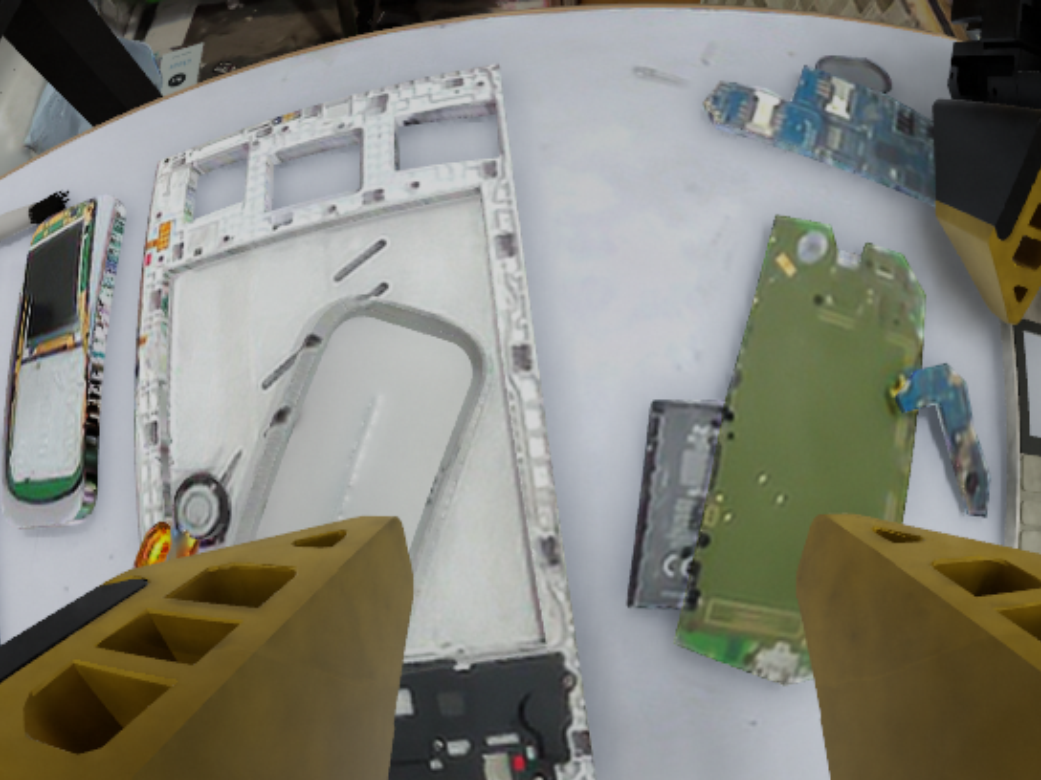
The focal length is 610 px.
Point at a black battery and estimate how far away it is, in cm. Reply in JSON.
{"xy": [670, 467], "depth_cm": 14.9}
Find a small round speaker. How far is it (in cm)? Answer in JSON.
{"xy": [196, 515], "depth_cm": 14.7}
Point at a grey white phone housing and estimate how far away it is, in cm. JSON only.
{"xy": [309, 369], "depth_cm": 15.4}
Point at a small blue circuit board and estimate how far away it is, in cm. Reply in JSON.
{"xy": [967, 452], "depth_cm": 14.9}
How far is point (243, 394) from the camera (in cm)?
15.5
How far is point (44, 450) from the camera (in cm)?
14.9
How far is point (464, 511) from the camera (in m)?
0.150
